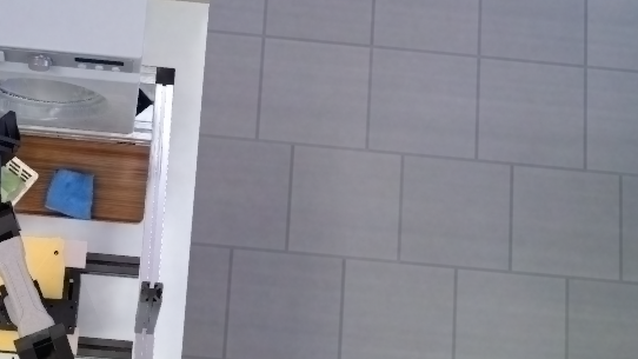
Input: How much is the width of the blue cloth at (64, 195)? Answer in m.
Output: Probably around 0.10m.
Input: distance camera the washing machine at (111, 15)
Answer in m.
Output: The washing machine at (111, 15) sits about 2.82m away.
Input: What's the depth of the blue cloth at (64, 195) in this frame? Answer in m.
Output: The depth is 3.21m.
Input: Measure the blue cloth at (64, 195) to the washing machine at (111, 15), straight line. Answer in m.
Output: Close to 0.54m.
